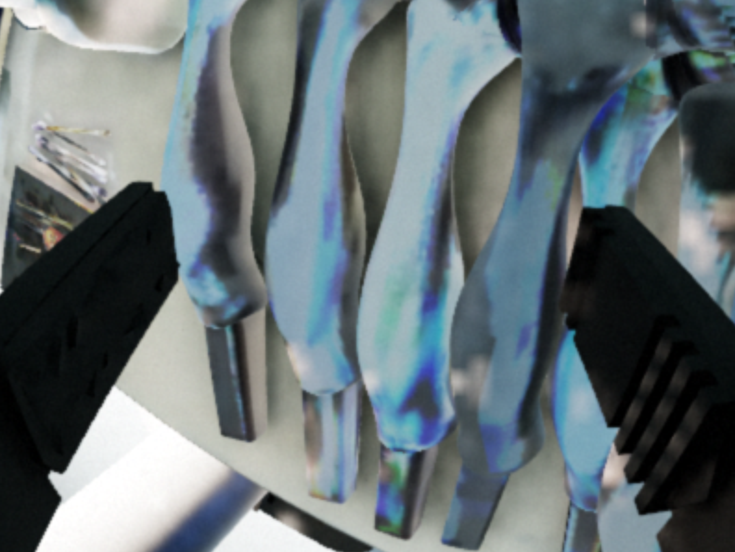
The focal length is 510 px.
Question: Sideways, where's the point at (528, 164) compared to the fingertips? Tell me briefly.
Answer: 4.2 centimeters to the right, roughly.

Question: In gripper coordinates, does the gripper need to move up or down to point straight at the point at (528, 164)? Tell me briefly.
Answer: It's down.

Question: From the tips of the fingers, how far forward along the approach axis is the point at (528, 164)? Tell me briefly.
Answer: The point at (528, 164) is 7.9 centimeters ahead.

